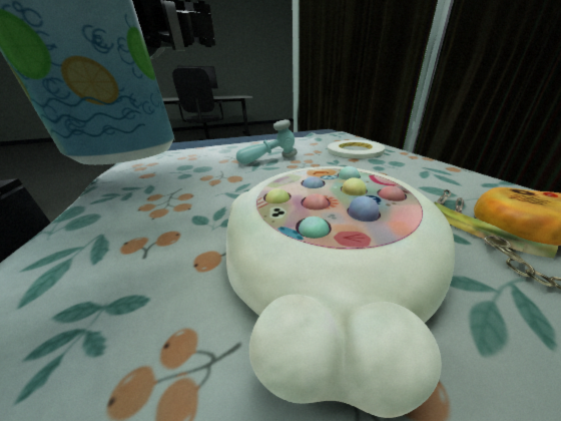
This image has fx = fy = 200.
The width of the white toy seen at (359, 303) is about 13.7 centimetres.
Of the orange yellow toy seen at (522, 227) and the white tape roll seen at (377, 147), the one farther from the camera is the white tape roll.
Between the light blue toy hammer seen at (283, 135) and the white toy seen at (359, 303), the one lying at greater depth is the light blue toy hammer.
